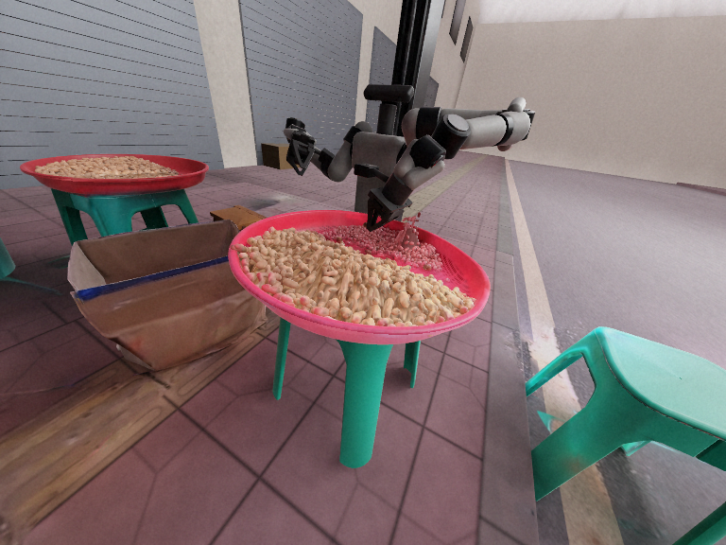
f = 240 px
Of pixel <400, 46> and the green plastic stool at <666, 381>, the one nearer the lens is the green plastic stool at <666, 381>.
The z-distance from the camera to the brown cardboard box at <184, 300> is 69 cm.
Seen from the camera, the red basket at <458, 267> lies at a depth of 57 cm.
